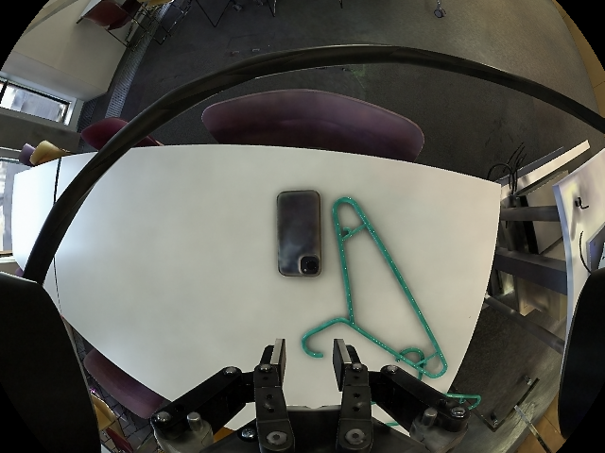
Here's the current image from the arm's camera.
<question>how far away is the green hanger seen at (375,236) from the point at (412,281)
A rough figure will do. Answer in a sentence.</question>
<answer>The straight-line distance between the point at (412,281) and the green hanger seen at (375,236) is 11 centimetres.</answer>
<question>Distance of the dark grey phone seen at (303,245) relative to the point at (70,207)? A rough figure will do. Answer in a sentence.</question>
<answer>Measured point to point, the point at (70,207) and the dark grey phone seen at (303,245) are 38 centimetres apart.</answer>
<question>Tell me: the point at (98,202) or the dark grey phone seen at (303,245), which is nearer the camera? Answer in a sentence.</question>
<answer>Between the point at (98,202) and the dark grey phone seen at (303,245), the one that comes first in depth is the dark grey phone seen at (303,245).</answer>
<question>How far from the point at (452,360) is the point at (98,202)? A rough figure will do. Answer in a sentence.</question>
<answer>The point at (452,360) lies at a distance from the point at (98,202) of about 103 centimetres.</answer>
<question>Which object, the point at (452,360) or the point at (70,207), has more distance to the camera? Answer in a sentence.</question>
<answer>Comparing how far the point at (452,360) and the point at (70,207) are from the camera, the farther is the point at (452,360).</answer>
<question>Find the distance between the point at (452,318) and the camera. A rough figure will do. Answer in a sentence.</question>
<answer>The camera sees the point at (452,318) at a depth of 37 centimetres.</answer>
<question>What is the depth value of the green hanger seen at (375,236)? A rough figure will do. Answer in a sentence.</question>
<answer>The green hanger seen at (375,236) lies at roughly 38 centimetres from the camera.</answer>
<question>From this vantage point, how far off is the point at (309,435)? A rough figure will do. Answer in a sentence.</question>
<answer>The distance from the camera to the point at (309,435) is 6 centimetres.</answer>
